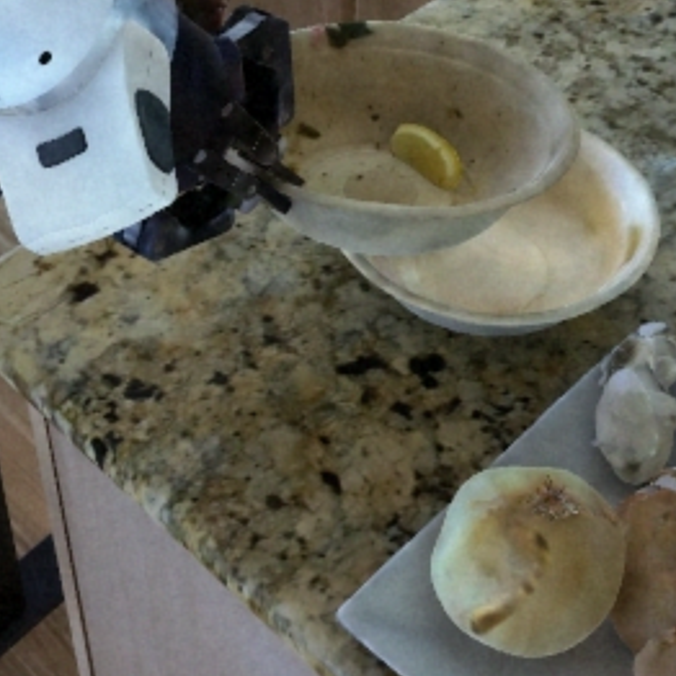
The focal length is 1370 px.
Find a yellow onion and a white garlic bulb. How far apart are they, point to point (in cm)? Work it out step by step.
Yellow onion: at (553, 535), depth ≈ 62.7 cm
White garlic bulb: at (630, 434), depth ≈ 73.8 cm
Offset across the image ≈ 7.7 cm
Depth offset = 73.8 - 62.7 = 11.1 cm
Total distance = √(offset across the image² + depth offset²) = √(7.7² + 11.1²) = 13.5 cm
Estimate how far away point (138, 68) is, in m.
0.514
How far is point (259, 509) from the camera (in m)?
0.765
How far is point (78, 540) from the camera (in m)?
1.044
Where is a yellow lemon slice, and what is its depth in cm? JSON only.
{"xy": [403, 148], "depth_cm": 80.9}
